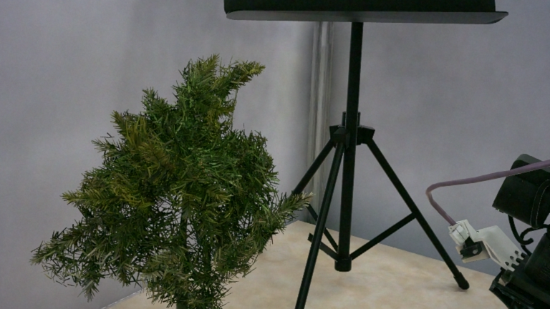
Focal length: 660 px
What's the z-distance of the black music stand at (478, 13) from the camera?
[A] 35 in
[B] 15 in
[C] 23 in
A
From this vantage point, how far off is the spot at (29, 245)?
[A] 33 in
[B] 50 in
A
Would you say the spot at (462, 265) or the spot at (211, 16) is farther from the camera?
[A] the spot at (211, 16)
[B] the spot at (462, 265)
B
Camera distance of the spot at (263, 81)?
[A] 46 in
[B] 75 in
A
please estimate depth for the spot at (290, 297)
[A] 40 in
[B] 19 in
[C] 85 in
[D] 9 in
A
